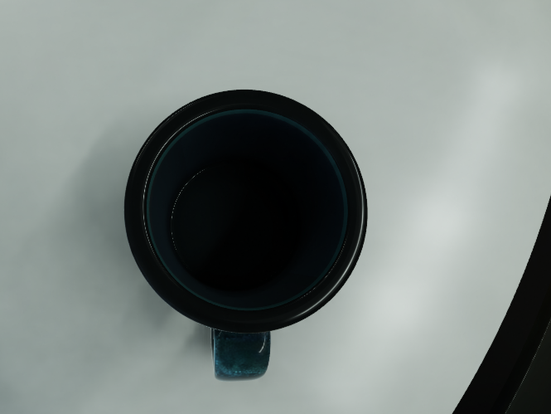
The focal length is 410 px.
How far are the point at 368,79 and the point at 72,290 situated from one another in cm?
25.3

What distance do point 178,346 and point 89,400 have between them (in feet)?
0.233

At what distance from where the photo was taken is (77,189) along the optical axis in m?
0.239

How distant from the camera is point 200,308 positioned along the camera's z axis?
0.156 meters

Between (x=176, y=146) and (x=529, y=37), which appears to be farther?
(x=529, y=37)

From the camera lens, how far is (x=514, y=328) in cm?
122.5

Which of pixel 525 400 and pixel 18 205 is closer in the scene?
pixel 18 205

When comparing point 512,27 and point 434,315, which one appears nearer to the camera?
point 434,315

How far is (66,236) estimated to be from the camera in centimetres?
23.4

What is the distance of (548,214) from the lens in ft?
4.310

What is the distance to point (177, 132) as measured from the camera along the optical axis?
16.4 centimetres

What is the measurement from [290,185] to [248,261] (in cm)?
5.2

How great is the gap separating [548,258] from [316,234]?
4.878ft

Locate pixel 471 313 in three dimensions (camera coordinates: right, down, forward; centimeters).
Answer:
(15.1, 8.0, 27.9)

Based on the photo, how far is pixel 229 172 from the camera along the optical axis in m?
0.245

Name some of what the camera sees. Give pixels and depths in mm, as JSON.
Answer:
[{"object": "dark blue mug", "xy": [279, 239], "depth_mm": 245}]

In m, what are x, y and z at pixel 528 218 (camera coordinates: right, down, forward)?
(0.215, 0.012, 0.300)

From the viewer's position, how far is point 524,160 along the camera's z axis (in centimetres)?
30.7
